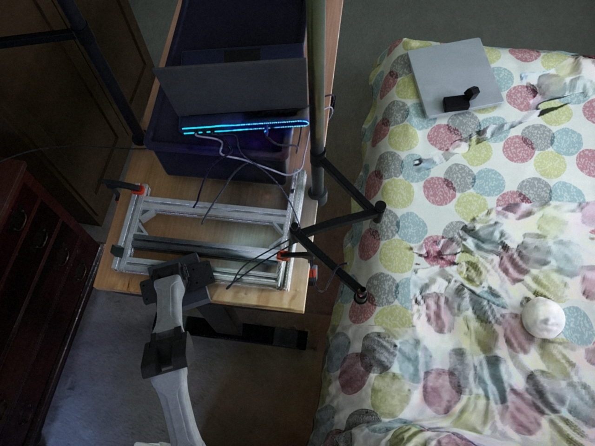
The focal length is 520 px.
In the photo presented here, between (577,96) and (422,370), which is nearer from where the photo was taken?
(422,370)

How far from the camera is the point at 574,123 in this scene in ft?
6.438

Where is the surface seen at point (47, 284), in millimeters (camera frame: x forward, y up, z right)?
(1821, -216, -878)

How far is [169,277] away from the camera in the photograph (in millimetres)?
1267

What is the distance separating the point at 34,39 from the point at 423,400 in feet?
4.814

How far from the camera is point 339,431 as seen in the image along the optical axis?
1629 millimetres

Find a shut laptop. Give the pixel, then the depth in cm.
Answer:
(433, 82), 201.7 cm

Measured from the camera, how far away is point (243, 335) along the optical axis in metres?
1.979

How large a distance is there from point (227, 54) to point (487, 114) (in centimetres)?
105.5

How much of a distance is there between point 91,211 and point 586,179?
77.10 inches

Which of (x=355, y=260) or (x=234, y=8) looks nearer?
(x=234, y=8)

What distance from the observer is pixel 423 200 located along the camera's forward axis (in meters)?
1.841

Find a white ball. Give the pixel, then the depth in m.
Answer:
[545,315], 1.541 m

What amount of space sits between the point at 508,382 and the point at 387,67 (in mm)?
1318

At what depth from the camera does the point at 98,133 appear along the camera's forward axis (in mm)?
2181

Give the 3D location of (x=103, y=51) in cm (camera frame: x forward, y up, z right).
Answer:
(211.7, 70.1, -79.3)

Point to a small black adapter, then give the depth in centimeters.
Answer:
(469,95), 192.4 centimeters

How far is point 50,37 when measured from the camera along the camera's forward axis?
1243mm

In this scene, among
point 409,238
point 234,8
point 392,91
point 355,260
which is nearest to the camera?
point 234,8

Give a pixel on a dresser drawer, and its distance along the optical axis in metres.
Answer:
(42,226), 1.733 metres

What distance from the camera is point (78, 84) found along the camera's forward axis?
1.972m
